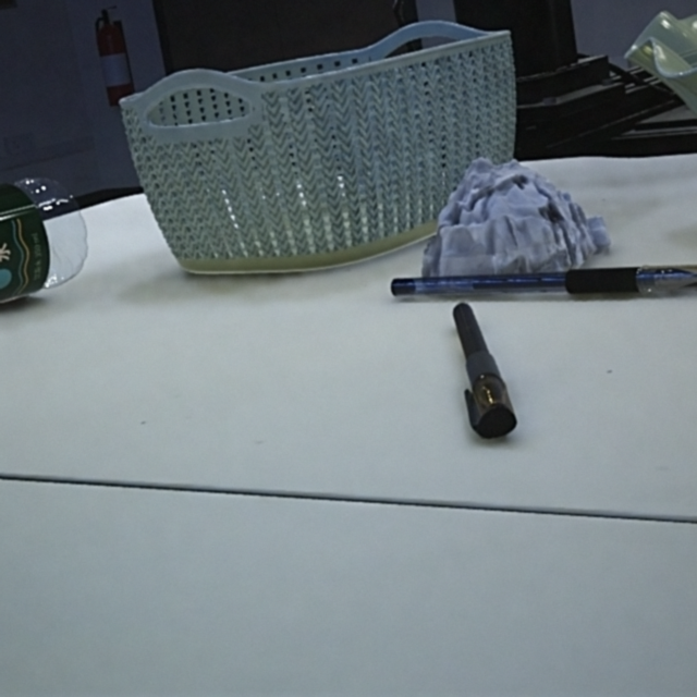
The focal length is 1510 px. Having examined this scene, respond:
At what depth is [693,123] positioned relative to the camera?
3.801ft

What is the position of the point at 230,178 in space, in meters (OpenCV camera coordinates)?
(-0.058, -0.083, 0.736)

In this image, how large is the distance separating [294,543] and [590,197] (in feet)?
1.609

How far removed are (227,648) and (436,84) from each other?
491mm

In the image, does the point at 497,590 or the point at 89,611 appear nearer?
the point at 497,590

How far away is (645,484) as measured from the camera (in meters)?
0.376

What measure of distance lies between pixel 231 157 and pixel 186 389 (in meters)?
0.212

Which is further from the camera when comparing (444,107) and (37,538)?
(444,107)

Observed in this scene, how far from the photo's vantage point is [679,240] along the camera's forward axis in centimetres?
67.0

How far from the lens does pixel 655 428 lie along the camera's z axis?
16.44 inches

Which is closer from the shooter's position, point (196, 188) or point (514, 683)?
point (514, 683)

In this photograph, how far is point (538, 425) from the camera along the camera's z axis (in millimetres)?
438

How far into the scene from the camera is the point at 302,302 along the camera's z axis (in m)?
0.670

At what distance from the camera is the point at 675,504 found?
1.178ft

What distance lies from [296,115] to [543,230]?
14.6 cm

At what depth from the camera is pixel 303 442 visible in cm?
45.9

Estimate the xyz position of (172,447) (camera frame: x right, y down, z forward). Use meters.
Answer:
(-0.055, 0.031, 0.477)
